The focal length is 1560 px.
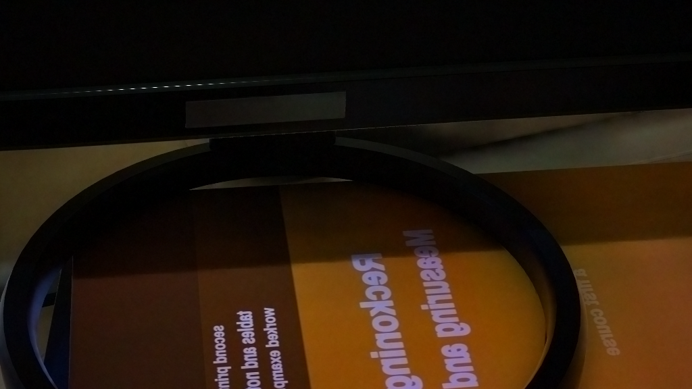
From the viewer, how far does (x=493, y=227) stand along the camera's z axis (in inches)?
23.01

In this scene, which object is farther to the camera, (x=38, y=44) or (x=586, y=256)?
(x=586, y=256)

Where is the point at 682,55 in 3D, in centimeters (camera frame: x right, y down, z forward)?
(10.6, -4.4, 48.9)

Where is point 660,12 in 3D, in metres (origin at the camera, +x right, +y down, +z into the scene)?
(0.098, -0.057, 0.484)

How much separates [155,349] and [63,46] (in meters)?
0.119

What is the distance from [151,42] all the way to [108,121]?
0.028 m

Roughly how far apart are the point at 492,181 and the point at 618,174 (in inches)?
2.03

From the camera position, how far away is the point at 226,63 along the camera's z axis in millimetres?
472

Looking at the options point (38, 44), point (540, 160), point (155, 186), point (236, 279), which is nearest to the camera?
point (38, 44)

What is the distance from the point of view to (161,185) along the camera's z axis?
0.601 m

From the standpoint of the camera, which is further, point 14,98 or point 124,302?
point 124,302

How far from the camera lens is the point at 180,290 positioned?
55.7 cm

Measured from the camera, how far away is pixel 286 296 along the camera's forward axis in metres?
0.555

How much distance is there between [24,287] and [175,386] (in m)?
0.066

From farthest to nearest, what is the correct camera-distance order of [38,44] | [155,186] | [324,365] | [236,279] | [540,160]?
[540,160] → [155,186] → [236,279] → [324,365] → [38,44]

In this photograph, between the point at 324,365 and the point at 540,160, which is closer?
the point at 324,365

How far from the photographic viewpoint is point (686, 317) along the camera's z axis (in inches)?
21.64

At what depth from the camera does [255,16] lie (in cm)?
46.6

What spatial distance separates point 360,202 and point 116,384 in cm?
13.6

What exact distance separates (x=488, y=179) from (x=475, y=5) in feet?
0.514

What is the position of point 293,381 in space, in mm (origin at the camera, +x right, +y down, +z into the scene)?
(-17, 62, 516)

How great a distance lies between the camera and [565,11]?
47.9 centimetres

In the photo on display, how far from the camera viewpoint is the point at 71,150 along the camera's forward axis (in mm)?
759
